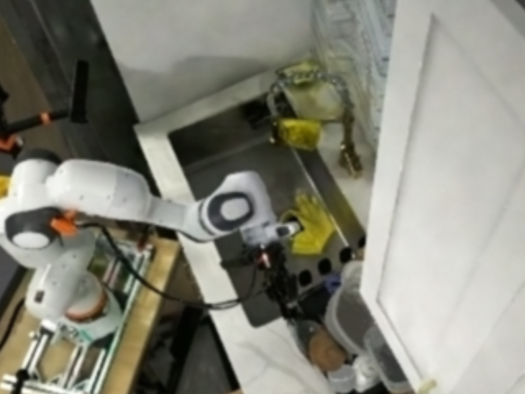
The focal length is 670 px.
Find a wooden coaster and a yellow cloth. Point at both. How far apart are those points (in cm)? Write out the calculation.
Wooden coaster: pixel (328, 353), depth ≈ 154.4 cm
Yellow cloth: pixel (307, 132), depth ≈ 186.0 cm
Offset across the image ≈ 53.8 cm
Depth offset = 186.0 - 154.4 = 31.6 cm
Straight-line distance = √(offset across the image² + depth offset²) = √(53.8² + 31.6²) = 62.4 cm
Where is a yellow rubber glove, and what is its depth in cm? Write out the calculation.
Location: (320, 227)
Edge pixels: (311, 203), (315, 254)
Size in the image = √((315 - 311)² + (254 - 203)²) = 51 px
Real size ≈ 17.5 cm
Depth = focal length · real size / size in the image = 670 · 17.5 / 51 = 229.9 cm
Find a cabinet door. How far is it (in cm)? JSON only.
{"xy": [479, 220], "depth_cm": 73.6}
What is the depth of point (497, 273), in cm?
73.0
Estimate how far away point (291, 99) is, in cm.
211.2
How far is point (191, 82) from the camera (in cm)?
206.4
